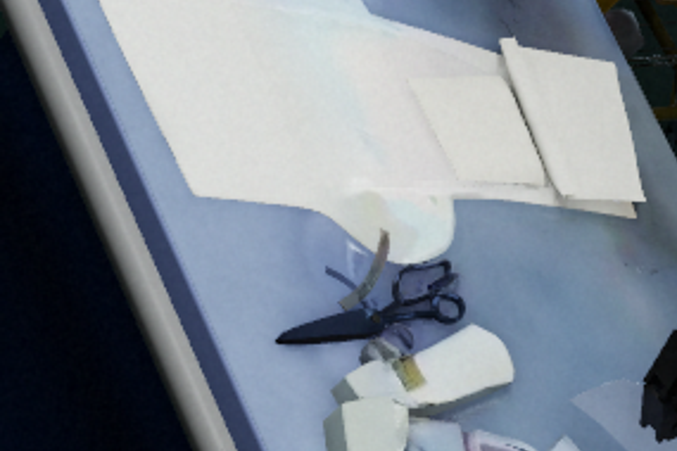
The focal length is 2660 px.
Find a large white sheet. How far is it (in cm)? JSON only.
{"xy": [345, 117], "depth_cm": 260.0}
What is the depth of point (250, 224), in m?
2.445
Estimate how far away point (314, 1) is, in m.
2.668
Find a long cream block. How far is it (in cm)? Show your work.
Position in the image: (452, 376)
Edges: (413, 353), (435, 415)
Size in pixels = √((435 − 413)² + (415 − 353)²) = 66 px
Physical size ≈ 6.0 cm
Distance from the camera = focal length × physical size / size in pixels = 2660 × 6.0 / 66 = 241.8 cm
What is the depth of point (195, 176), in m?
2.428
